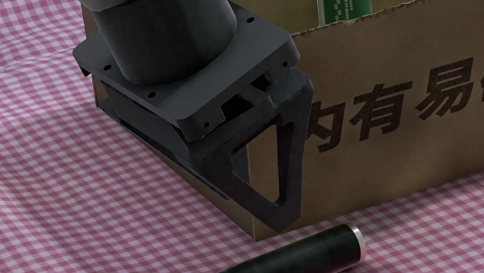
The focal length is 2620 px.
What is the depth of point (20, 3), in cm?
158.3
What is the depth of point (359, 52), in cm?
128.7
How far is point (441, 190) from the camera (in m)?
1.338
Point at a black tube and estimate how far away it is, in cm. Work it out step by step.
Pixel: (345, 235)
Edges: (333, 226), (350, 267)
Apparent size = √((350 - 333)² + (267 - 226)²) = 44 px
Physical size ≈ 2.1 cm
Depth = focal length × physical size / apparent size = 2620 × 2.1 / 44 = 125.0 cm
